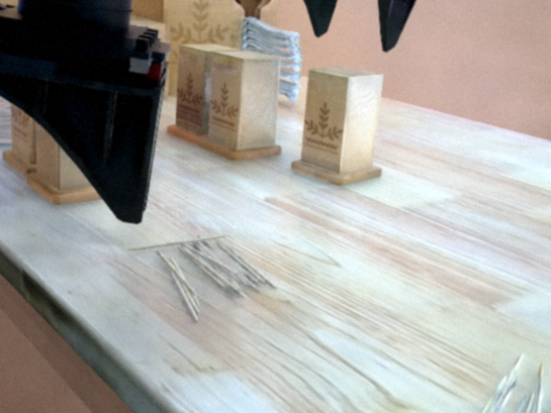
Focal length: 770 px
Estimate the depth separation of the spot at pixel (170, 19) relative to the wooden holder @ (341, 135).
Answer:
28.1 cm
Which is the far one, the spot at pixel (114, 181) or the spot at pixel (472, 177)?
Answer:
The spot at pixel (472, 177)
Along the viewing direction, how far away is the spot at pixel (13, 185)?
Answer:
54.7 cm
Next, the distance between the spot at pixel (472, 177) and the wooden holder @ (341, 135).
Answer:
13.6 cm
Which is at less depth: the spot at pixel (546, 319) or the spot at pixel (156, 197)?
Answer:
The spot at pixel (546, 319)
